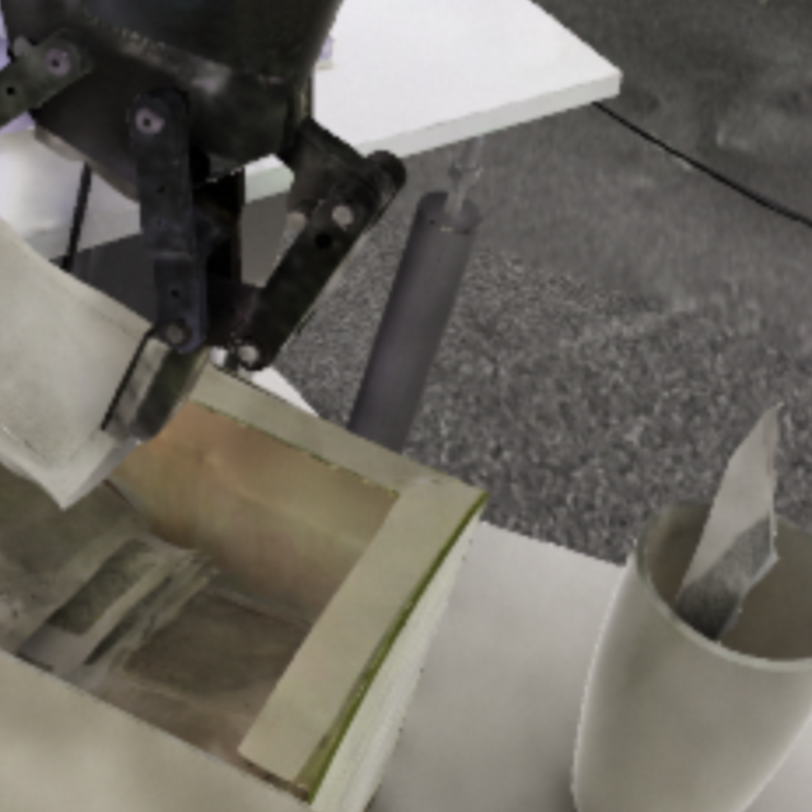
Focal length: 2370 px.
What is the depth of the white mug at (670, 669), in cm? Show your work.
Physical span ~ 6.6 cm
Edge pixels: (599, 634), (800, 735)
Span in pixels = sqrt((800 - 599)**2 + (735 - 634)**2) = 225 px
Distance from the camera = focal length * physical span / span in pixels = 2370 * 6.6 / 225 = 69.5 cm
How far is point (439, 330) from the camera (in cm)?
147.7
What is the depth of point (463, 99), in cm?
136.8
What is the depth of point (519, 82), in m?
1.403
